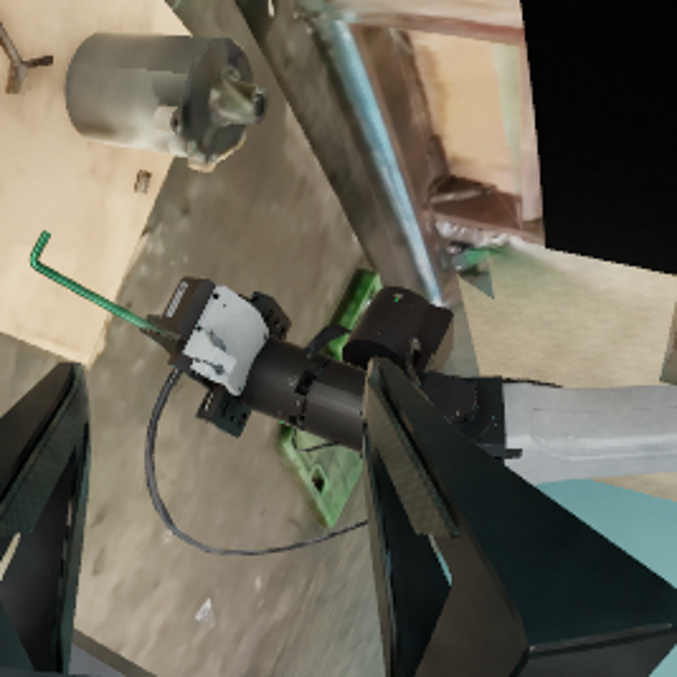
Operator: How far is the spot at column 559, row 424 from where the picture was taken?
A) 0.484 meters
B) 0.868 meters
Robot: A
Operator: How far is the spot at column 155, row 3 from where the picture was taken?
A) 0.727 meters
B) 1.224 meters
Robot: A
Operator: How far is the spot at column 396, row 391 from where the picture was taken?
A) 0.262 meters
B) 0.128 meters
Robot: B
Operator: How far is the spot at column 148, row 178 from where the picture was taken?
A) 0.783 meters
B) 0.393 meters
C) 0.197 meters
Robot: A
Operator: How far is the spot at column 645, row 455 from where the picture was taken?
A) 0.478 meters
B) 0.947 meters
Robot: A
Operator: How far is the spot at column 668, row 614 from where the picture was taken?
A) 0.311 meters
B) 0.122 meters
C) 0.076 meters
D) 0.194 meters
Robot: C
